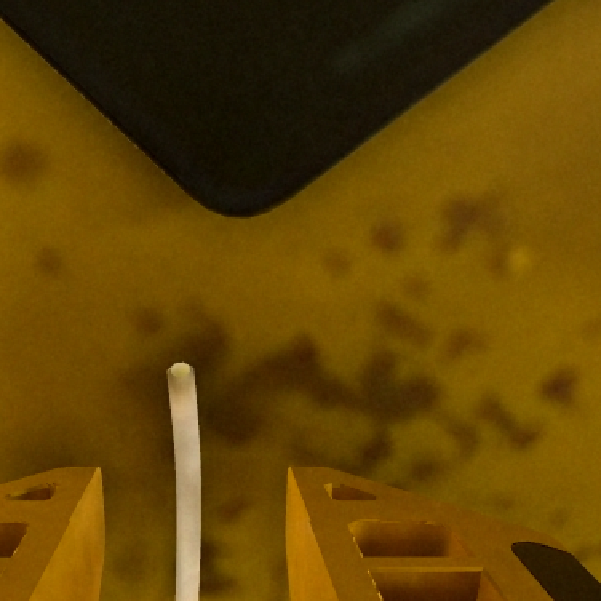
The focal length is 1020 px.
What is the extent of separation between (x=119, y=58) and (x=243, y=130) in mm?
14

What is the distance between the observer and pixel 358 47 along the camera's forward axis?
9.6cm

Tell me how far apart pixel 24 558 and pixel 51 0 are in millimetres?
54

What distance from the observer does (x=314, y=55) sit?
0.10 metres

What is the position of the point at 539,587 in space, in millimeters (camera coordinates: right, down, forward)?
(22, 26, 98)

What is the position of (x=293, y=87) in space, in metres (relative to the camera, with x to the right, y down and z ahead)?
(-0.001, -0.021, 0.098)

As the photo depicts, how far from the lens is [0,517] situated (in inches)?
4.40

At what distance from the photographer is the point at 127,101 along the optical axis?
9.8cm

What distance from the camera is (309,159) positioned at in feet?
0.34

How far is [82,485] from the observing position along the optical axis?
0.403 ft

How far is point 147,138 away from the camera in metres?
0.10

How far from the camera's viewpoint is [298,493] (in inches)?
4.90
